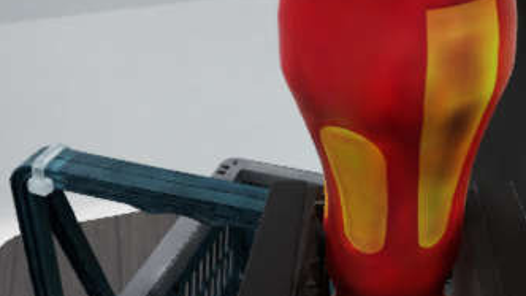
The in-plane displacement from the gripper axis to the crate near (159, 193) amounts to 3 inches to the left and 2 inches down.
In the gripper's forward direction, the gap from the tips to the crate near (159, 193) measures 4 inches.
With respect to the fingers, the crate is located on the left.
